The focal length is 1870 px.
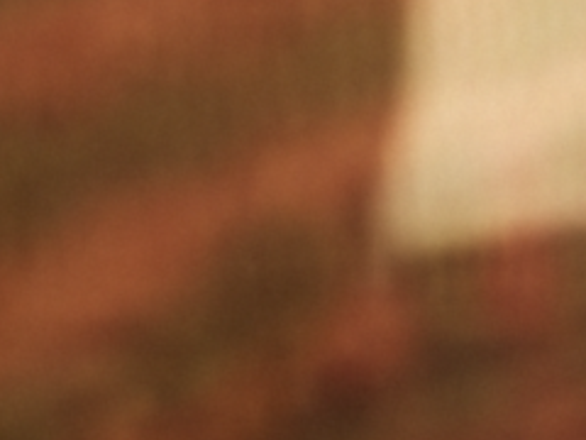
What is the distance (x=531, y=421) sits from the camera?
91 mm

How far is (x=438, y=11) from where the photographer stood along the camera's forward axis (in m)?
0.083

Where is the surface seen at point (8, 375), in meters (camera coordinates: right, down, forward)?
(-0.011, 0.006, 0.078)

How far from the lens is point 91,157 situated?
0.254 ft

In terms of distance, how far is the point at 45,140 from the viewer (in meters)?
0.076

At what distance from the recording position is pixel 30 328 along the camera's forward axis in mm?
78

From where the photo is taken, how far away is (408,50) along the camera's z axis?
83 millimetres

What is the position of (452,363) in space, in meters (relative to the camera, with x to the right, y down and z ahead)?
(0.007, 0.007, 0.088)

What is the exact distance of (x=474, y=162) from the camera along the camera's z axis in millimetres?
85

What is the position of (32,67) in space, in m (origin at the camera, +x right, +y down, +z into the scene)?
(-0.010, -0.006, 0.076)

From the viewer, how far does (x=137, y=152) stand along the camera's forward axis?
0.078 m

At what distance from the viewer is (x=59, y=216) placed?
7.7 cm
